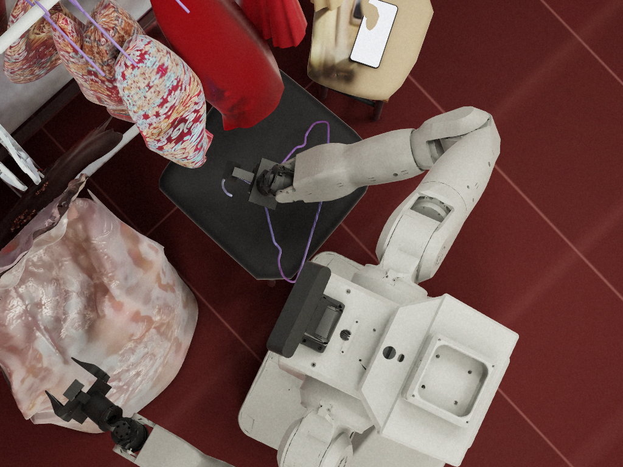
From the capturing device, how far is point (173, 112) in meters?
3.57

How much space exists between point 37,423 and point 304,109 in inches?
40.43

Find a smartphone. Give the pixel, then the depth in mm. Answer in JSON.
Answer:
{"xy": [368, 44], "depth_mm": 4262}

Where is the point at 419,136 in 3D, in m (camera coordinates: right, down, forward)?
(0.225, -0.202, 3.704)

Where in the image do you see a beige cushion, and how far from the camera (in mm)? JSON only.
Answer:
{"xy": [416, 19], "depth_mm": 4286}

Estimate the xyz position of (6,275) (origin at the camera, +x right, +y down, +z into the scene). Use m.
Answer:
(-0.655, 0.091, 3.827)

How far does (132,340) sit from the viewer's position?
406.1 cm

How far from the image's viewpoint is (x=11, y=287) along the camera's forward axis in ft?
13.15

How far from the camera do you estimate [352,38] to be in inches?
168.01

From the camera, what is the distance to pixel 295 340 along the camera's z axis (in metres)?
3.12

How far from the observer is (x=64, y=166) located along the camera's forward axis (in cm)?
419.3

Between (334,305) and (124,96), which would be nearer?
(334,305)

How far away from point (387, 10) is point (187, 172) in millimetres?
618

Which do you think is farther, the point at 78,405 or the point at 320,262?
the point at 320,262

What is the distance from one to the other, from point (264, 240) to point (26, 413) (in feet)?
2.25

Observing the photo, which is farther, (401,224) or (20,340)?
(20,340)

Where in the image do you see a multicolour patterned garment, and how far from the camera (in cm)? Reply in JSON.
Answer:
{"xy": [165, 114], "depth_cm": 354.9}

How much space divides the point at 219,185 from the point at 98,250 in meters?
0.37

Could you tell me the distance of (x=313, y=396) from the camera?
327.6 centimetres

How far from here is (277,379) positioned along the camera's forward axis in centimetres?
437.0
